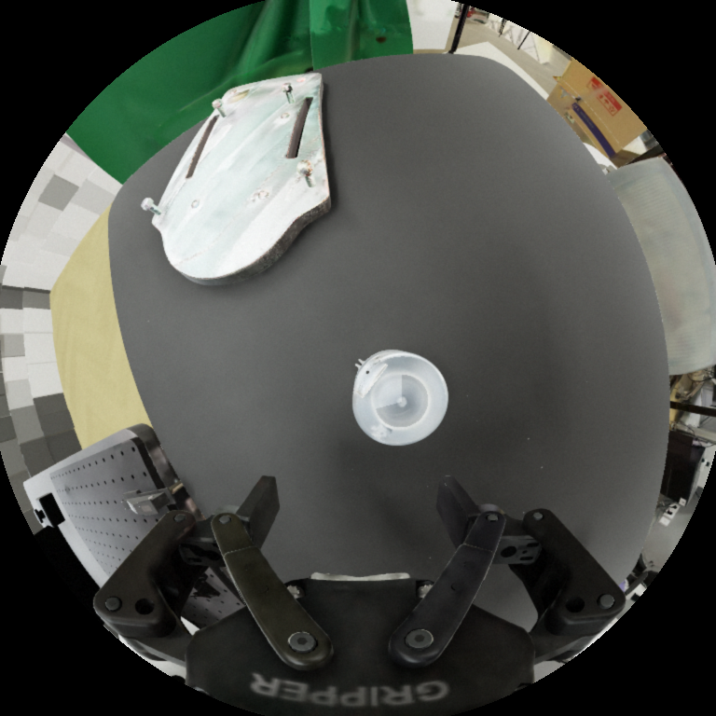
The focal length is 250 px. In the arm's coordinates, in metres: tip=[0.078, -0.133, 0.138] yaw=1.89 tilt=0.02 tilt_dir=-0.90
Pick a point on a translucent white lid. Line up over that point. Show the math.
Translucent white lid: at (410, 411)
Where the gripper would land: (359, 440)
Gap right in the image ~ 0.030 m
Gap up in the image ~ 0.037 m
Image right, in the arm's axes = (cos(yaw), sin(yaw)) = (cos(1.89), sin(1.89)) = (-0.314, 0.949)
Image up, in the arm's axes = (-sin(yaw), cos(yaw)) = (-0.949, -0.314)
Move = gap right * image right + gap up * image up = 0.030 * (-0.314, 0.949) + 0.037 * (-0.949, -0.314) = (-0.045, 0.017) m
New position = tip + move = (0.078, -0.133) + (-0.045, 0.017) = (0.033, -0.116) m
Length of the move = sqrt((-0.045)**2 + 0.017**2) = 0.048 m
Lined up to begin with (within 0.02 m)? 0.048 >= 0.02, so no
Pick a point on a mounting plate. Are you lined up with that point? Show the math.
Mounting plate: at (228, 235)
Where the gripper would land: (359, 440)
Gap right in the image ~ -0.107 m
Gap up in the image ~ 0.167 m
Image right, in the arm's axes = (cos(yaw), sin(yaw)) = (cos(1.89), sin(1.89)) = (-0.314, 0.949)
Image up, in the arm's axes = (-sin(yaw), cos(yaw)) = (-0.949, -0.314)
Move = gap right * image right + gap up * image up = -0.107 * (-0.314, 0.949) + 0.167 * (-0.949, -0.314) = (-0.125, -0.154) m
New position = tip + move = (0.078, -0.133) + (-0.125, -0.154) = (-0.047, -0.287) m
Length of the move = sqrt((-0.125)**2 + (-0.154)**2) = 0.198 m
Lined up (within 0.02 m)? 0.198 >= 0.02, so no
